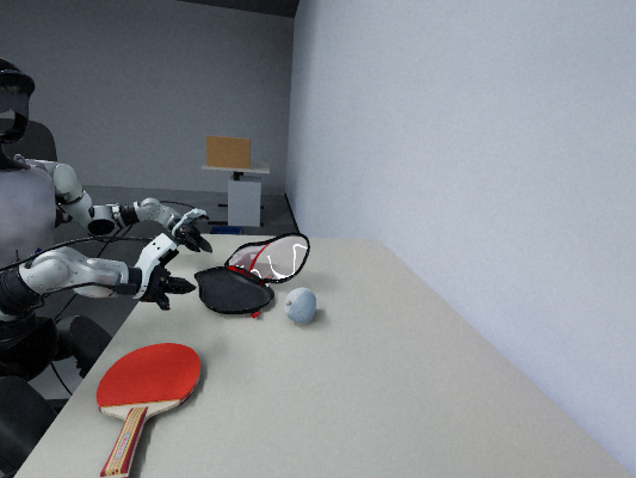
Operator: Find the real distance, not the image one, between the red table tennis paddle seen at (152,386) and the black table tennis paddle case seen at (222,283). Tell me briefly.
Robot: Around 15.7 in.
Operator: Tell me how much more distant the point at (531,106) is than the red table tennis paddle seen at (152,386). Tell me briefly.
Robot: Roughly 6.5 in.
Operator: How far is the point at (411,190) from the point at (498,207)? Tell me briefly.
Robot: Around 16.9 in.
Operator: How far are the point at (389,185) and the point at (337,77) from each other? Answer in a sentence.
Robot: They're about 49.2 in apart.
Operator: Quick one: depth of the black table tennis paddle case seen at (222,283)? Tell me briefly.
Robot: About 35.0 in.
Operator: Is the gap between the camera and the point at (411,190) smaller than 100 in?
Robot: yep
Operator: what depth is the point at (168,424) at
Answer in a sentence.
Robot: It's about 18.3 in away.
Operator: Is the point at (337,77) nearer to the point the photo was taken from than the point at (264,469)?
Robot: nope
